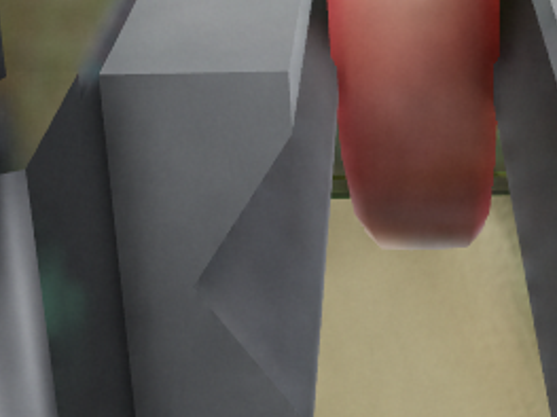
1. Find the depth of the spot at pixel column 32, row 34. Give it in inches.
2.4
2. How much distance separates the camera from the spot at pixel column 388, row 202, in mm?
114
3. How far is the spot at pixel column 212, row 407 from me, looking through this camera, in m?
0.066
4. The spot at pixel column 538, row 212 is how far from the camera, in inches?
3.2
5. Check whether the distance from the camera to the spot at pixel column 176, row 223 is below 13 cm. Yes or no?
yes
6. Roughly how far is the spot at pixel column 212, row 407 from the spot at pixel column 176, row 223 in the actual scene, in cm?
0.9
